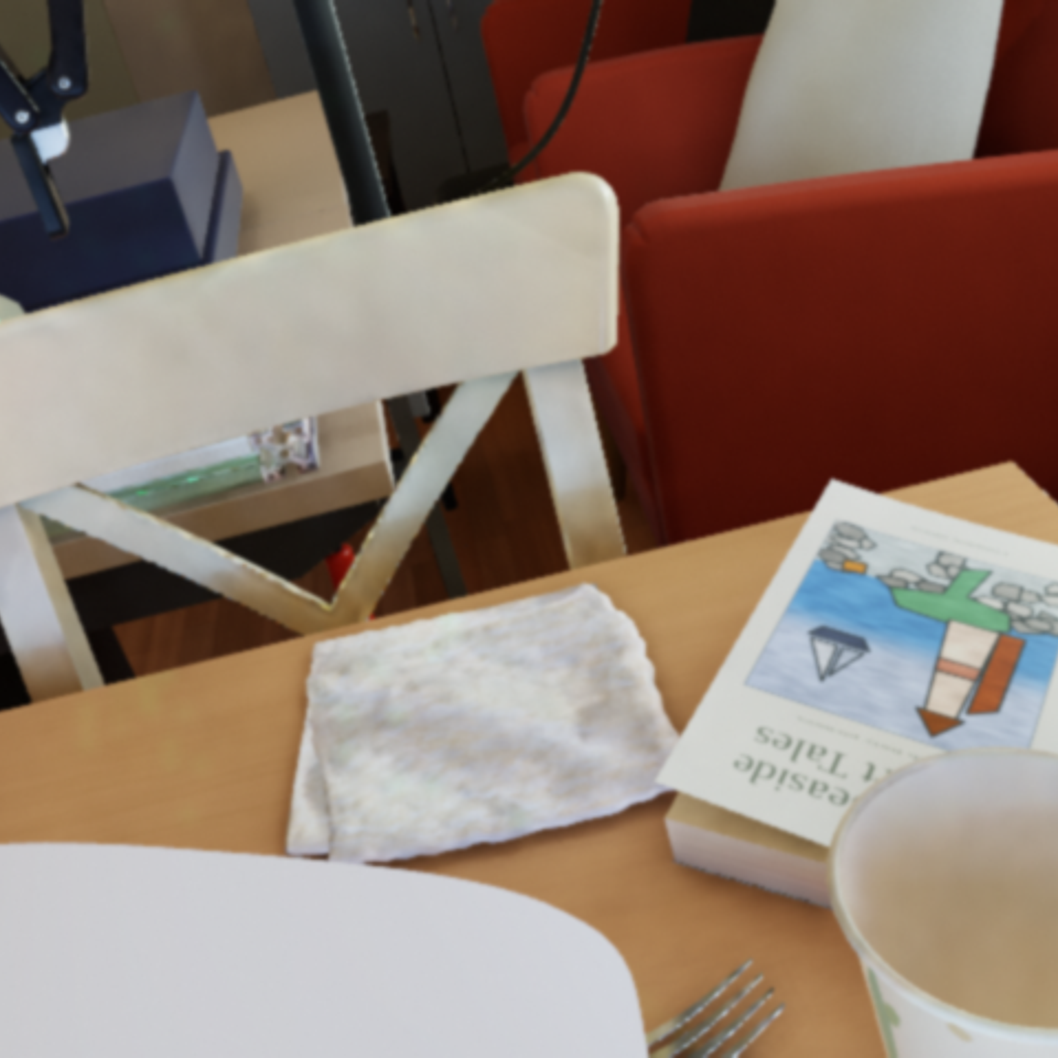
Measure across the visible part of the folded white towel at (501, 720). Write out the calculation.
True span ≈ 16.5 cm
Edges: (297, 766), (656, 687)
Span in the image = √((656 - 297)² + (766 - 687)²) = 368 px
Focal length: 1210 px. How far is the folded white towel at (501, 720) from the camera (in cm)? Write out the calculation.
Distance = focal length · true span / span in the image = 1210 · 16.5 / 368 = 54.3 cm
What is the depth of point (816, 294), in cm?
121.3
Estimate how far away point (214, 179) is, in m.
1.299
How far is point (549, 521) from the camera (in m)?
2.082
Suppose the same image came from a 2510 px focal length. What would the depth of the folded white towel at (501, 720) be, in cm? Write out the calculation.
Distance = focal length · true span / span in the image = 2510 · 16.5 / 368 = 112.5 cm
